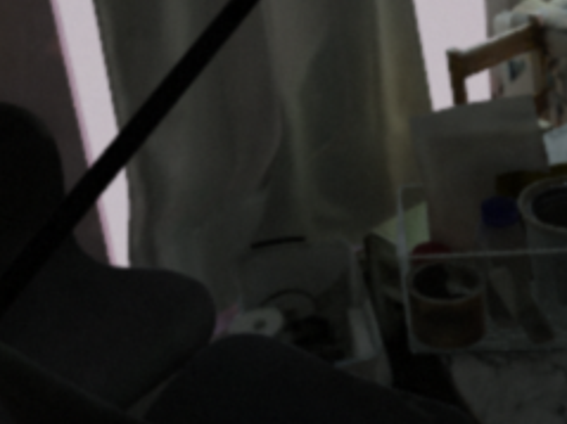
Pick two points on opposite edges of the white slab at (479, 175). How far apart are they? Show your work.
Real size ≈ 14.0 cm
Edges: (422, 187), (550, 161)
Size in the image = √((550 - 422)² + (187 - 161)²) = 131 px
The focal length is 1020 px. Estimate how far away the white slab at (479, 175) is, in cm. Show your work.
Depth = focal length × real size / size in the image = 1020 × 14.0 / 131 = 109.0 cm
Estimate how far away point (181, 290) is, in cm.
174.7
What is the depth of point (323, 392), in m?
1.500
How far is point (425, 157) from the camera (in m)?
1.108
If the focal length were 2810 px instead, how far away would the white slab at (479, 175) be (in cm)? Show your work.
Depth = focal length × real size / size in the image = 2810 × 14.0 / 131 = 300.3 cm
